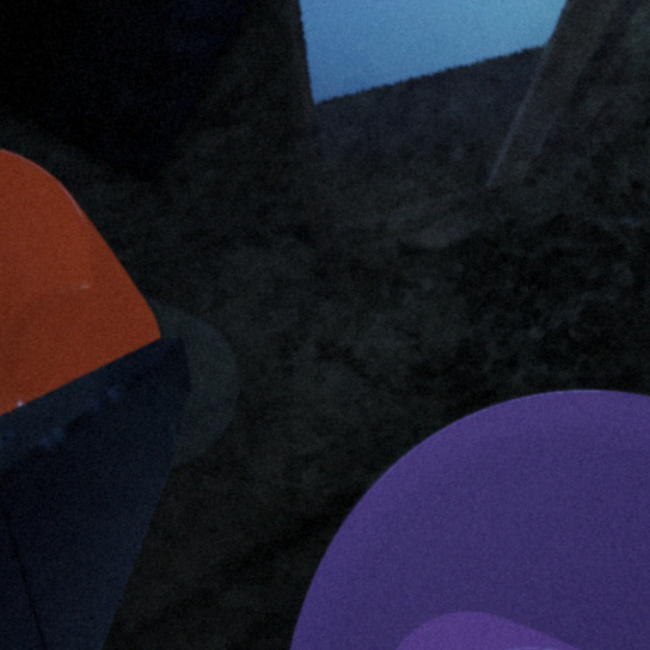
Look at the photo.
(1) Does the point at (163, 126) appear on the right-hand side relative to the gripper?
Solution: no
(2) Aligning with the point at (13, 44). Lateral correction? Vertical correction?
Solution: left by 15.2 cm; up by 4.9 cm
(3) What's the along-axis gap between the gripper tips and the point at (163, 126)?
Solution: 15.3 cm
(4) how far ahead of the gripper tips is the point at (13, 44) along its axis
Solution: 17.3 cm
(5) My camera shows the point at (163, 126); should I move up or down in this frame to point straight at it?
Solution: up
